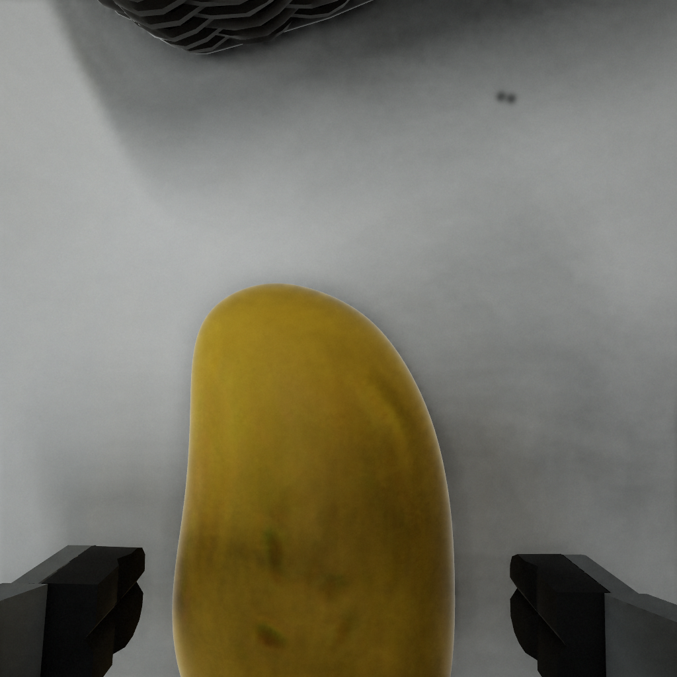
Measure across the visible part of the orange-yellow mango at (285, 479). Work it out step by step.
Real size ≈ 5.3 cm
Opposite edges: (186, 479), (446, 479)
Size in the image = 446 - 186 = 260 px
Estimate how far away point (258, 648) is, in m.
0.068
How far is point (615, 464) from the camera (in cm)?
12.1
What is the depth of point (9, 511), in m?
0.117
